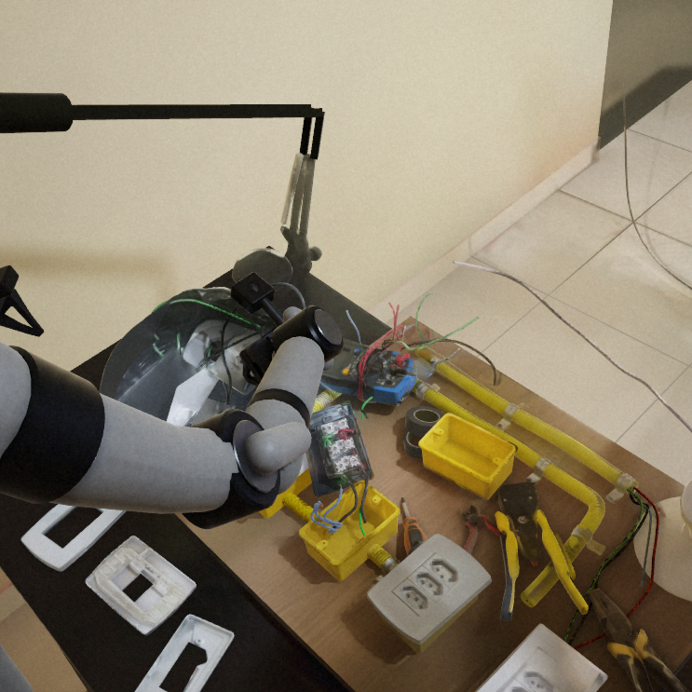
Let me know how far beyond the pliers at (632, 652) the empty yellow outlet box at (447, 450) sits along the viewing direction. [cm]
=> Depth difference is 23.2cm.
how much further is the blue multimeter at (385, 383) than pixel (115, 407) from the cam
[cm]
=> by 60.3cm
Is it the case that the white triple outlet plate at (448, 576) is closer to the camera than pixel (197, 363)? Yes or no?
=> yes
